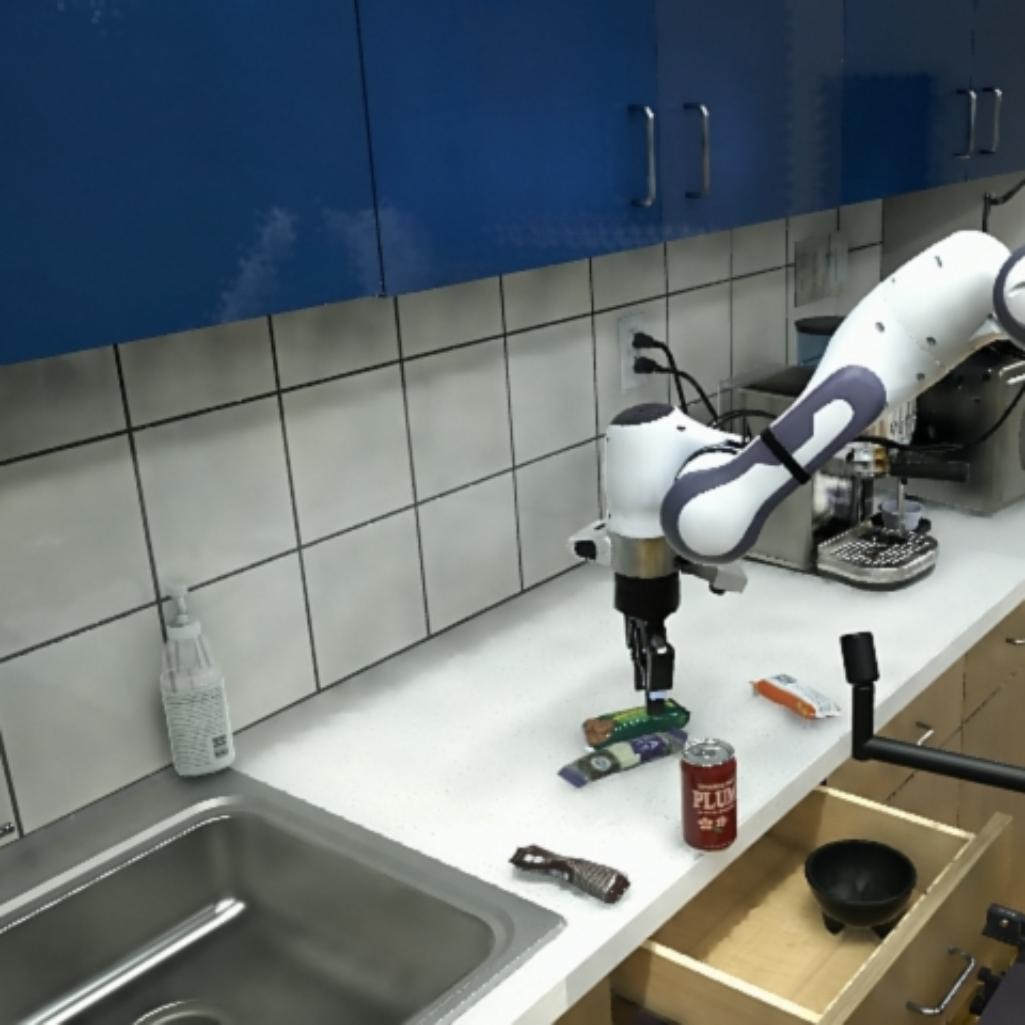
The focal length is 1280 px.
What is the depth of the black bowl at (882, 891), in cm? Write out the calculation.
Real size ≈ 11.2 cm
Opposite edges: (807, 883), (911, 892)
Size in the image = √((911 - 807)² + (892 - 883)²) = 104 px
Distance = focal length × real size / size in the image = 1280 × 11.2 / 104 = 137.8 cm
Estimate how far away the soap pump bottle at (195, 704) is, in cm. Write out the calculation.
Real size ≈ 22.7 cm
Opposite edges: (175, 583), (207, 773)
Size in the image = √((207 - 175)² + (773 - 583)²) = 193 px
Distance = focal length × real size / size in the image = 1280 × 22.7 / 193 = 150.5 cm
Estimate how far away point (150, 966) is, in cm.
134.4
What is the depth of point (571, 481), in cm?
203.6
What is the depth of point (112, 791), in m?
1.448
